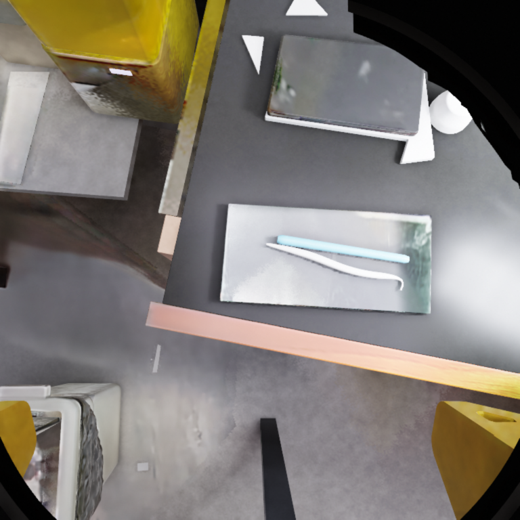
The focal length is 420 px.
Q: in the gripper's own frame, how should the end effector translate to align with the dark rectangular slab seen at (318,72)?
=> Right by 0.064 metres, up by 0.099 metres.
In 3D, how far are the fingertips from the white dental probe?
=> About 0.298 metres.
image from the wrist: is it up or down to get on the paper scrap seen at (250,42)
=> Up.
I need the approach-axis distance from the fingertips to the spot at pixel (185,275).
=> About 0.287 metres.
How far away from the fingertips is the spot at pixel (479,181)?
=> About 0.402 metres.
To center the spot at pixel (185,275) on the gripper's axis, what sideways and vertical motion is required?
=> Left by 0.064 metres, down by 0.082 metres.
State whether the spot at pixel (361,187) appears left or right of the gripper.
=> Right.
